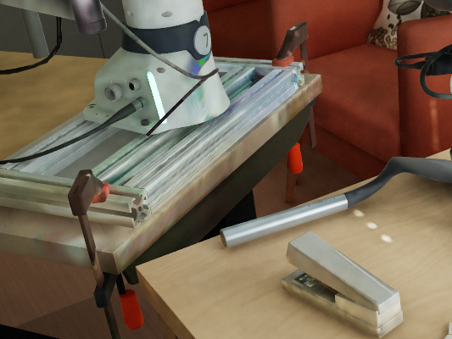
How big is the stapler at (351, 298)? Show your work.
Real size ≈ 13.5 cm
Edges: (286, 253), (394, 327)
Size in the image = √((394 − 286)² + (327 − 253)²) = 131 px
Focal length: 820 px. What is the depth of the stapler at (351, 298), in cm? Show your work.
Depth = focal length × real size ÷ size in the image = 820 × 13.5 ÷ 131 = 84.5 cm
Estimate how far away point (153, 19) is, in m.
1.110
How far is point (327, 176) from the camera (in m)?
2.722
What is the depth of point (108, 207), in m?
1.030
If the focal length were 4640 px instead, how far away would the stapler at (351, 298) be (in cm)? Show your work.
Depth = focal length × real size ÷ size in the image = 4640 × 13.5 ÷ 131 = 478.2 cm
